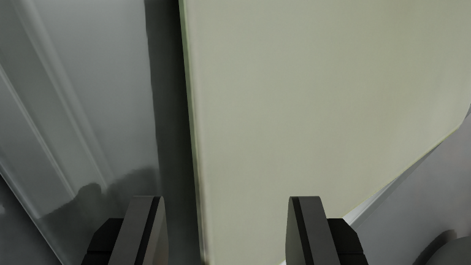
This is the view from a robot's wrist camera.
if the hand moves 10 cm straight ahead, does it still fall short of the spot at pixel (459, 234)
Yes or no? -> Yes.
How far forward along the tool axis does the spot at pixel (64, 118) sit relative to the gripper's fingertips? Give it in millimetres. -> 13 mm.
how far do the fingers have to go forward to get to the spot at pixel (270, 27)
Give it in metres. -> 0.045 m.
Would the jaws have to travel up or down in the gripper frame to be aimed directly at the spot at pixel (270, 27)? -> Up.
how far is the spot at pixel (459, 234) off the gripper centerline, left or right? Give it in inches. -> 9.1 in to the right.
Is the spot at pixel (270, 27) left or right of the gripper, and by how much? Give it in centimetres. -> 1.2 cm to the right.
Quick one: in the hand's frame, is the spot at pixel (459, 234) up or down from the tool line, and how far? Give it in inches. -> 9.5 in down.
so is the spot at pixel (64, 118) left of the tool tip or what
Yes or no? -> Yes.
